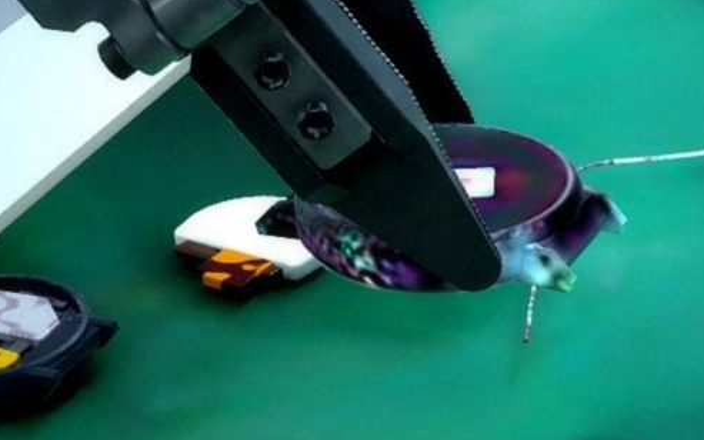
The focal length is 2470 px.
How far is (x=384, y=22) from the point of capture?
40.6 centimetres

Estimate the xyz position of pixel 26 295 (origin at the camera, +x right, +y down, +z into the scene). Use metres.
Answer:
(-0.065, 0.015, 0.494)

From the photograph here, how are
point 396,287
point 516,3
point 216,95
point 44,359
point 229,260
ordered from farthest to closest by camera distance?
point 516,3
point 229,260
point 44,359
point 396,287
point 216,95

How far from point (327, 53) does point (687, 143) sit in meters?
0.229

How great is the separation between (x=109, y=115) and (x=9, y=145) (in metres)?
0.067

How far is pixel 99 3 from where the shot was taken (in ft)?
1.094

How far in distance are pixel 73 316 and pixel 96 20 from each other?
0.160 m

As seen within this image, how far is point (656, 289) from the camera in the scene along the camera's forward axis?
0.503 metres

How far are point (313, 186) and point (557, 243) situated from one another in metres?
0.046

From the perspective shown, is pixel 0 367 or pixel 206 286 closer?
pixel 0 367

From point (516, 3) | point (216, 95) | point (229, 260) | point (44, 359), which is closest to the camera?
point (216, 95)

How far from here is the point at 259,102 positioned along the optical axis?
35.1cm

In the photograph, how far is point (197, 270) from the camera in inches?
20.13

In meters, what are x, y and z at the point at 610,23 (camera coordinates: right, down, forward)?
(0.065, -0.050, 0.625)

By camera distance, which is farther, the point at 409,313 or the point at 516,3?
the point at 516,3

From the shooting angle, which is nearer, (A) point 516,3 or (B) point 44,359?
(B) point 44,359

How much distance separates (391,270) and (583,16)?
10.37 inches

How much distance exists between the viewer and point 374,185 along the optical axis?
0.364m

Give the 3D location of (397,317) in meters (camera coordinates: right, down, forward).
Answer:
(0.009, 0.020, 0.498)

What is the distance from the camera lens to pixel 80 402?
476mm

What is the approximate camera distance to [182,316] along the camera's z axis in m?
0.503

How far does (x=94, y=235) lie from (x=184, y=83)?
0.260 feet

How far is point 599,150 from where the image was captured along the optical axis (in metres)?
0.561
